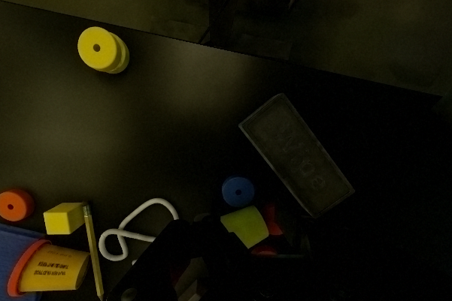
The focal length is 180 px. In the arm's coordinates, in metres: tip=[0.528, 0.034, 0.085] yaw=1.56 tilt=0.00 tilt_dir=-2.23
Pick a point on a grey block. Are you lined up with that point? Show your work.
Grey block: pixel (271, 133)
Going straight down, the gripper lands at: (238, 188)
Offset right in the image ≈ 0.025 m
Offset up in the image ≈ 0.066 m
Image right, in the arm's axes = (cos(yaw), sin(yaw)) = (cos(1.56), sin(1.56)) = (0.011, 1.000)
Image up, in the arm's axes = (-sin(yaw), cos(yaw)) = (-1.000, 0.011)
Move = offset right × image right + offset up × image up = 0.025 × (0.011, 1.000) + 0.066 × (-1.000, 0.011) = (-0.066, 0.026) m
Target = tip + move = (0.528, 0.034) + (-0.066, 0.026) = (0.462, 0.060) m
Length of the move = √((-0.066)² + 0.026²) = 0.071 m
Lined up (within 0.02 m)? 0.071 ≥ 0.02, so no
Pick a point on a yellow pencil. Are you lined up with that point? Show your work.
Yellow pencil: pixel (90, 227)
Going straight down, the gripper lands at: (238, 188)
Offset right in the image ≈ -0.174 m
Offset up in the image ≈ -0.049 m
Image right, in the arm's axes = (cos(yaw), sin(yaw)) = (cos(1.56), sin(1.56)) = (0.011, 1.000)
Image up, in the arm's axes = (-sin(yaw), cos(yaw)) = (-1.000, 0.011)
Move = offset right × image right + offset up × image up = -0.174 × (0.011, 1.000) + (-0.049) × (-1.000, 0.011) = (0.047, -0.175) m
Target = tip + move = (0.528, 0.034) + (0.047, -0.175) = (0.575, -0.141) m
Length of the move = √(0.047² + (-0.175)²) = 0.181 m
Lined up (within 0.02 m)? 0.181 ≥ 0.02, so no
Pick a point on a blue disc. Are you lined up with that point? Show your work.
Blue disc: pixel (244, 185)
Going straight down, the gripper lands at: (238, 188)
Offset right in the image ≈ 0.005 m
Offset up in the image ≈ 0.007 m
Image right, in the arm's axes = (cos(yaw), sin(yaw)) = (cos(1.56), sin(1.56)) = (0.011, 1.000)
Image up, in the arm's axes = (-sin(yaw), cos(yaw)) = (-1.000, 0.011)
Move = offset right × image right + offset up × image up = 0.005 × (0.011, 1.000) + 0.007 × (-1.000, 0.011) = (-0.007, 0.005) m
Target = tip + move = (0.528, 0.034) + (-0.007, 0.005) = (0.521, 0.039) m
Length of the move = √((-0.007)² + 0.005²) = 0.009 m
Lined up (within 0.02 m)? 0.009 < 0.02, so yes
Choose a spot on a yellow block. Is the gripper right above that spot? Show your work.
Yellow block: pixel (70, 221)
Going straight down, the gripper lands at: (238, 188)
Offset right in the image ≈ -0.184 m
Offset up in the image ≈ -0.032 m
Image right, in the arm's axes = (cos(yaw), sin(yaw)) = (cos(1.56), sin(1.56)) = (0.011, 1.000)
Image up, in the arm's axes = (-sin(yaw), cos(yaw)) = (-1.000, 0.011)
Move = offset right × image right + offset up × image up = -0.184 × (0.011, 1.000) + (-0.032) × (-1.000, 0.011) = (0.030, -0.184) m
Target = tip + move = (0.528, 0.034) + (0.030, -0.184) = (0.558, -0.150) m
Length of the move = √(0.030² + (-0.184)²) = 0.186 m
Lined up (within 0.02 m)? 0.186 ≥ 0.02, so no
